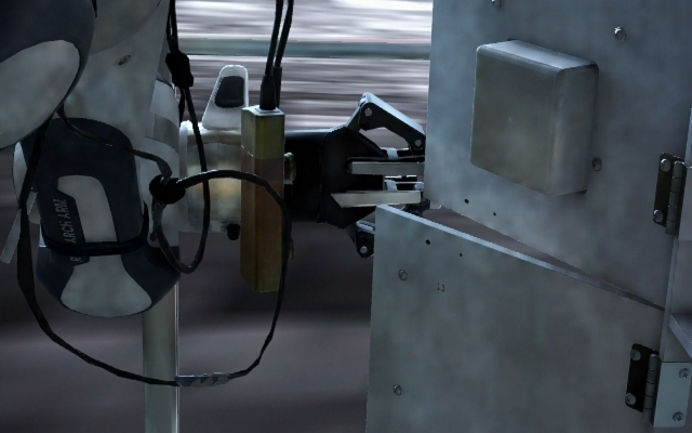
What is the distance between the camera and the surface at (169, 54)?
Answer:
91.8 cm
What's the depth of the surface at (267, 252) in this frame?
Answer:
92.8 cm
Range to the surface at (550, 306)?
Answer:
86.2 cm
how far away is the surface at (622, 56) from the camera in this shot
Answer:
79.1 cm
